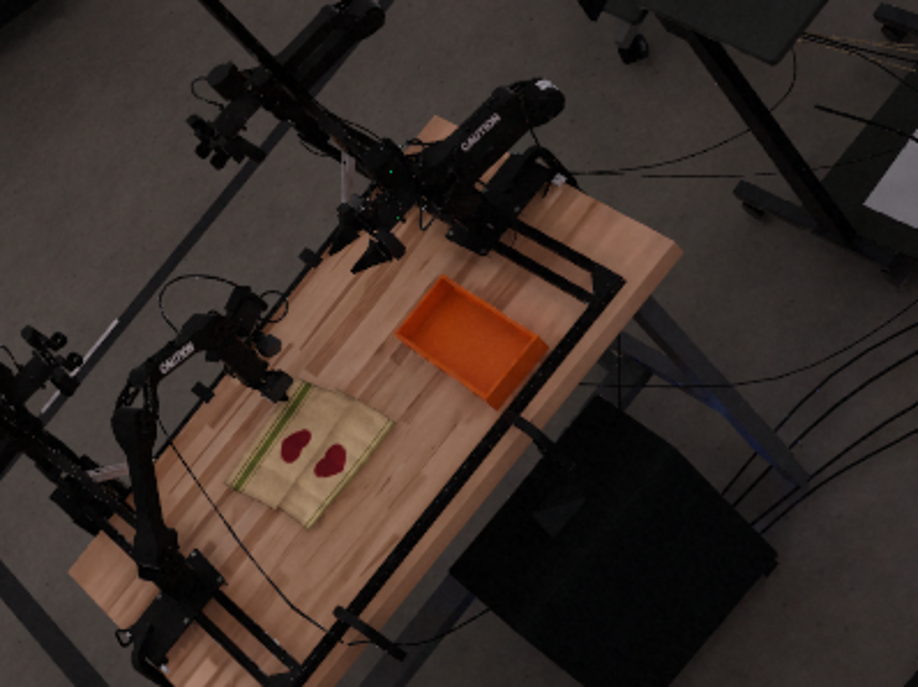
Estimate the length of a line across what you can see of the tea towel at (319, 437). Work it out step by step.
Actual span ≈ 27.3 cm
Opposite edges: (270, 507), (350, 394)
Apparent span = √((350 − 270)² + (507 − 394)²) = 138 px
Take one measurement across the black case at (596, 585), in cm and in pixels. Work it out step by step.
Actual span ≈ 46.8 cm
Opposite edges: (541, 652), (696, 468)
Apparent span = √((696 − 541)² + (652 − 468)²) = 241 px
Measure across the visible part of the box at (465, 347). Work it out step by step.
Actual span ≈ 16.0 cm
Opposite edges: (446, 375), (495, 306)
Apparent span = √((495 − 446)² + (375 − 306)²) = 85 px
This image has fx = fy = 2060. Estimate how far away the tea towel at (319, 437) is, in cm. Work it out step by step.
Distance = focal length × actual span ÷ apparent span = 2060 × 27.3 ÷ 138 = 407.5 cm
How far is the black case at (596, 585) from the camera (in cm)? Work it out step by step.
Distance = focal length × actual span ÷ apparent span = 2060 × 46.8 ÷ 241 = 400.0 cm
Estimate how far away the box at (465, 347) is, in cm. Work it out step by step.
Distance = focal length × actual span ÷ apparent span = 2060 × 16.0 ÷ 85 = 387.8 cm
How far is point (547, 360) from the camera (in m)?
3.763
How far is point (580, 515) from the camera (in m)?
4.009
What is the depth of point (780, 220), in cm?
474.4
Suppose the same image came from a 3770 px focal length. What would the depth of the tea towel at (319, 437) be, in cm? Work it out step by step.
Distance = focal length × actual span ÷ apparent span = 3770 × 27.3 ÷ 138 = 745.8 cm
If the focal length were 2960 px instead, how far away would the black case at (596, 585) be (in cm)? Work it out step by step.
Distance = focal length × actual span ÷ apparent span = 2960 × 46.8 ÷ 241 = 574.8 cm
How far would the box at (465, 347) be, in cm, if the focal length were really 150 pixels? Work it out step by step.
Distance = focal length × actual span ÷ apparent span = 150 × 16.0 ÷ 85 = 28.2 cm
